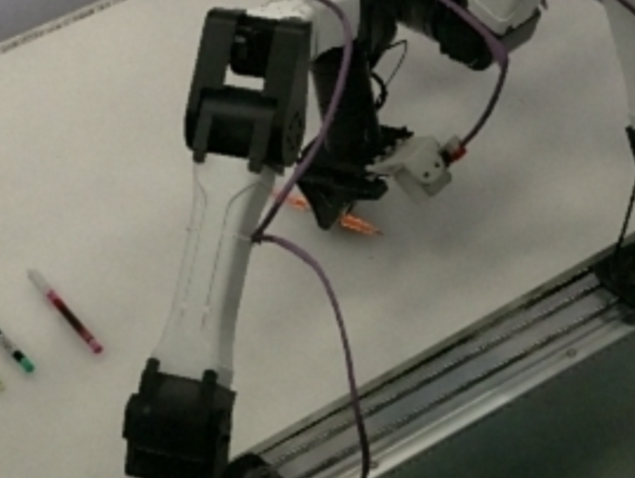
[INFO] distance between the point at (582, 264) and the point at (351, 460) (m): 0.36
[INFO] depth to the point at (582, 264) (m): 2.28
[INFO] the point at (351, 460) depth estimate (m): 2.07
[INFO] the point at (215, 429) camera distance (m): 1.91
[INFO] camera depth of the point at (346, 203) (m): 2.26
